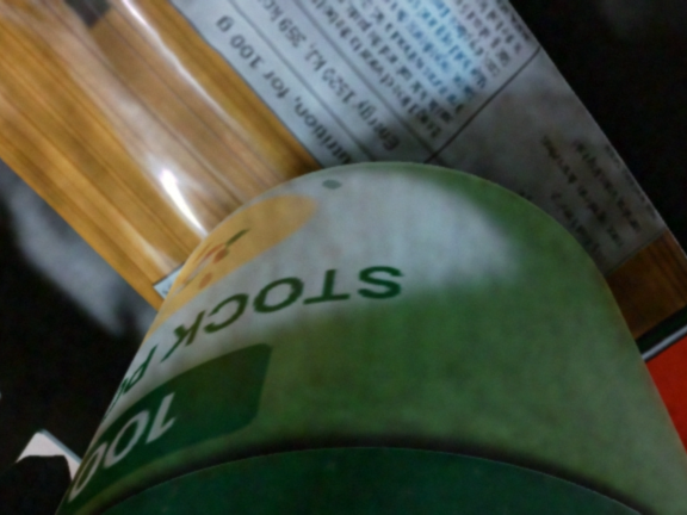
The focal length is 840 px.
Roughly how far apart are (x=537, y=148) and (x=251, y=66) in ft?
0.150

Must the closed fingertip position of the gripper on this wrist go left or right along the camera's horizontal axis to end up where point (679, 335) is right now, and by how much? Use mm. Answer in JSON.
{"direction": "right", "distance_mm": 53}

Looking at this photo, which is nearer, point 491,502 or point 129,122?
point 491,502

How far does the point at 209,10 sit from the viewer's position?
0.389 feet

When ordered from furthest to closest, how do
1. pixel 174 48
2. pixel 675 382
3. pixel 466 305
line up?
pixel 675 382
pixel 174 48
pixel 466 305

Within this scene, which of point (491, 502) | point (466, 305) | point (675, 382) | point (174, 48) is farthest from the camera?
point (675, 382)

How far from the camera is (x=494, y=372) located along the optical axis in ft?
0.215

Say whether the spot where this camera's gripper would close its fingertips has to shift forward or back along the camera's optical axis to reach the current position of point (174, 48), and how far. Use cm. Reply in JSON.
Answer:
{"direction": "forward", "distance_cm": 2.6}

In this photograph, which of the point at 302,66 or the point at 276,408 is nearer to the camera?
the point at 276,408

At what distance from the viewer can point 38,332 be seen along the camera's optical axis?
0.180 m

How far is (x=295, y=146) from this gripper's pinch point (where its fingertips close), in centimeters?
5.8

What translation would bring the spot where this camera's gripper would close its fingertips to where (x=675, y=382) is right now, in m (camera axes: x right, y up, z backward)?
(0.053, 0.008, -0.050)

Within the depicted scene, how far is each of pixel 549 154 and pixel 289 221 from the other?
5.6 cm

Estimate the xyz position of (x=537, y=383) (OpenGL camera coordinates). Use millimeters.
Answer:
(15, -10, -66)

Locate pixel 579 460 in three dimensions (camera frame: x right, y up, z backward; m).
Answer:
(0.017, -0.015, -0.060)

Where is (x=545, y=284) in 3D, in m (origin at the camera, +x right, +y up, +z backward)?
(0.020, -0.003, -0.084)

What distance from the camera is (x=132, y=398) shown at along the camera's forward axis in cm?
7.6

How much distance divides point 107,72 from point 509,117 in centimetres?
6.1

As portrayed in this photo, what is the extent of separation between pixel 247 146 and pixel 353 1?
27 millimetres

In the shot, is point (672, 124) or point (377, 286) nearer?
point (377, 286)

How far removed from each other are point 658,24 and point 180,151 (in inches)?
3.39

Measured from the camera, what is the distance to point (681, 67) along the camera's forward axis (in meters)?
0.151

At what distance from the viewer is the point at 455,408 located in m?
0.061

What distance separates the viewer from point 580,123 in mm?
131

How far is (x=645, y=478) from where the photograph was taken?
0.206 feet

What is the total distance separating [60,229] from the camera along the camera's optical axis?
17.5cm

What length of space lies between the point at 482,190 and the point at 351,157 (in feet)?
0.110
